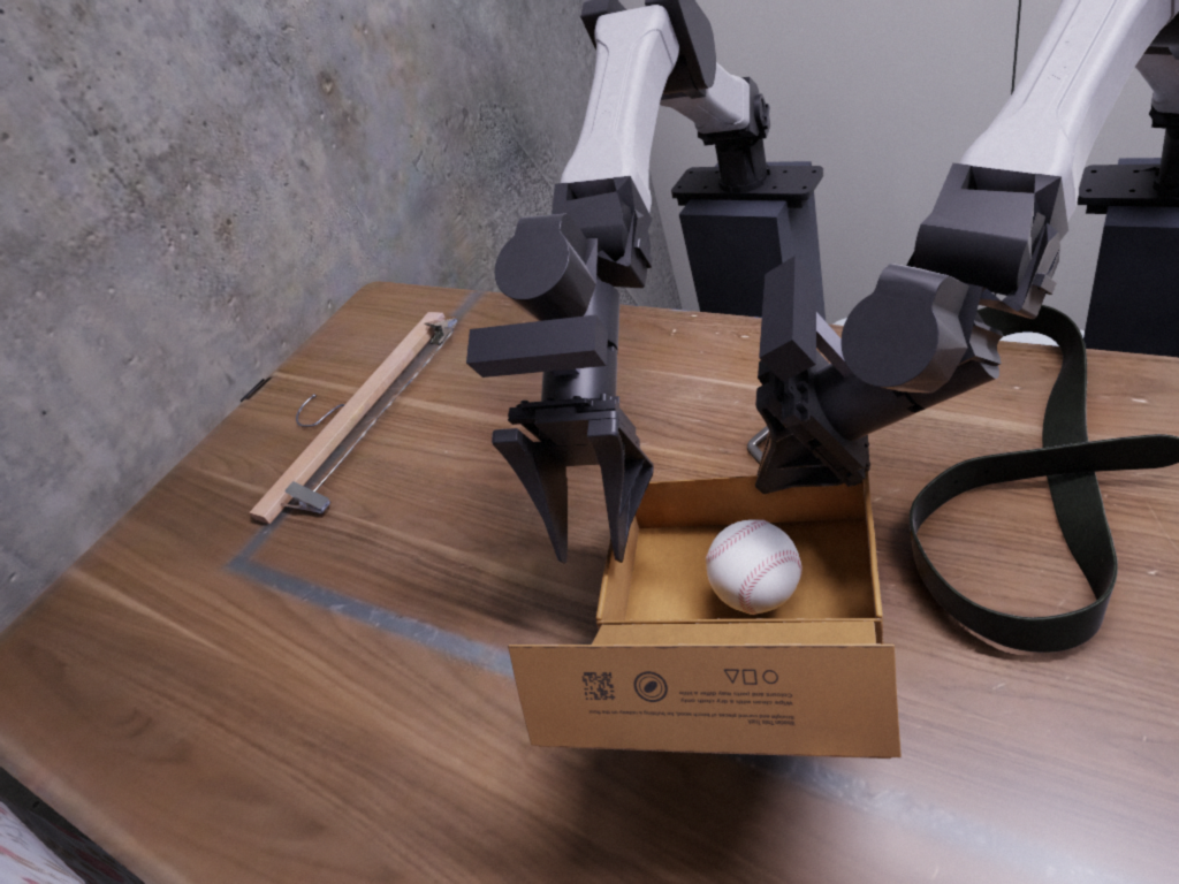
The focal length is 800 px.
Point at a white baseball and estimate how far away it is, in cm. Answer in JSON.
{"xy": [760, 561], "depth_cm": 58.5}
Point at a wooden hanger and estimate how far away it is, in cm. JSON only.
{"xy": [402, 353], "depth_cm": 101.3}
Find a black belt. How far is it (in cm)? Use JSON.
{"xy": [1064, 460], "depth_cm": 62.4}
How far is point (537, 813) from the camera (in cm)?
57.0
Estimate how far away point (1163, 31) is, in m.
0.562
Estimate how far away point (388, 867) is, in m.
0.571
